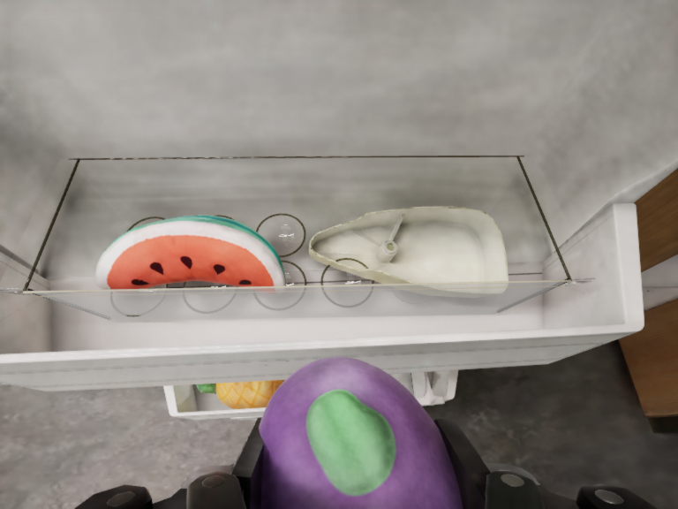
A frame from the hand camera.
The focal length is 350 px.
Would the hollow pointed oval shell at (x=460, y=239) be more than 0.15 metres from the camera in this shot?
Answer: yep
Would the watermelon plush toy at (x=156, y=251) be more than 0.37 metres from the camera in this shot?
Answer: nope
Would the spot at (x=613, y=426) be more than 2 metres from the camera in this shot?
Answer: nope
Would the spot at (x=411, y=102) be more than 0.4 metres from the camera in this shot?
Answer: nope
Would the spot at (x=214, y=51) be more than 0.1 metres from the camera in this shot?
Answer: yep
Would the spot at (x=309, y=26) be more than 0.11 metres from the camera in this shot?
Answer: yep
